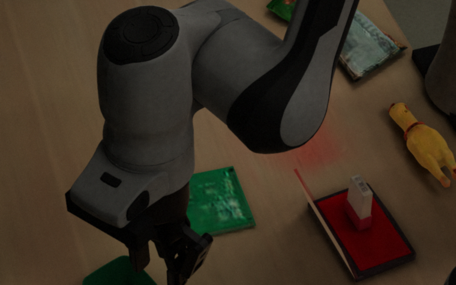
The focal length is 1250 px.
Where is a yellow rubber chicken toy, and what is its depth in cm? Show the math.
Location: (432, 156)
Opposite edges: (411, 152), (437, 132)
Span in the image = √((437 - 411)² + (152 - 132)²) = 33 px
Physical span ≈ 4.3 cm
Depth = focal length · physical span / span in the image = 1250 · 4.3 / 33 = 162.9 cm
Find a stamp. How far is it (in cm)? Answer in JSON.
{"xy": [360, 195], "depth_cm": 147.6}
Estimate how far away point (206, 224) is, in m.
1.528
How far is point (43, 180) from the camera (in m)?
1.581
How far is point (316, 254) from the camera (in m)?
1.504
